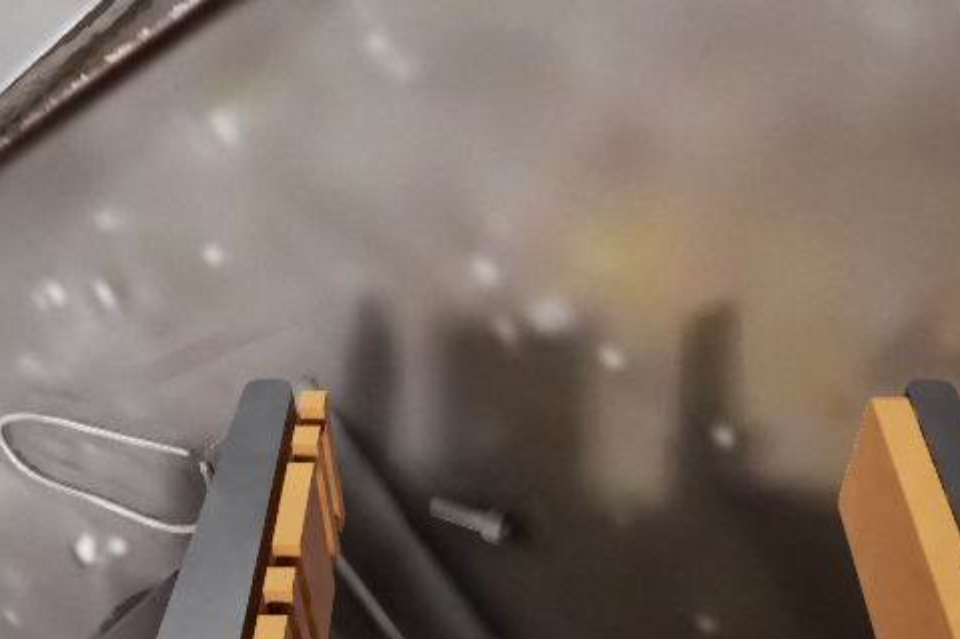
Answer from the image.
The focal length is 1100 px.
depth to point (29, 517): 27 centimeters
the small screw at (498, 521) offset from fingertips along pointing direction: 6 centimeters
tool tip to point (838, 257) along axis: 6 centimeters
the small screw at (498, 521) side-to-side offset from the jaws: left 1 centimeter
point (29, 517) horizontal side vs hand: left
